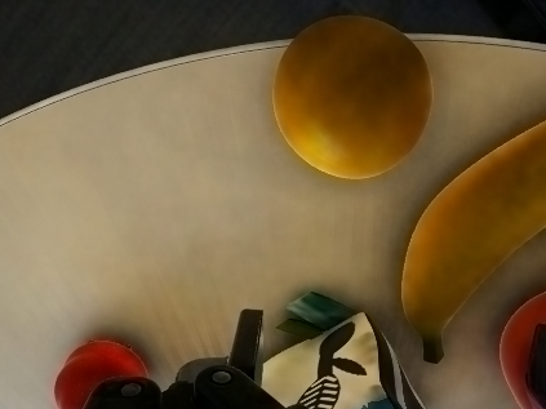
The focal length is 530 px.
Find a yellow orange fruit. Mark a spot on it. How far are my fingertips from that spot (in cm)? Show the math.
Where the fingertips would meet: at (391, 329), depth: about 17.4 cm
Yellow orange fruit: at (367, 112), depth: about 18.1 cm
Forward = object depth - fingertip depth = 18.1 - 17.4 = 0.7 cm
Right of the fingertips: about -0.7 cm
Down from the fingertips: about -7.3 cm
Total distance = sqrt(forward^2 + right^2 + down^2) = sqrt(0.7^2 + (-0.7)^2 + (-7.3)^2) = 7.4 cm
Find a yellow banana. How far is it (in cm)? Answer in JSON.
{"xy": [516, 170], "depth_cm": 21.2}
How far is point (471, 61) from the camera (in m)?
0.228
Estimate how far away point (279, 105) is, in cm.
19.8
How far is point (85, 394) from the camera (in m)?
0.249
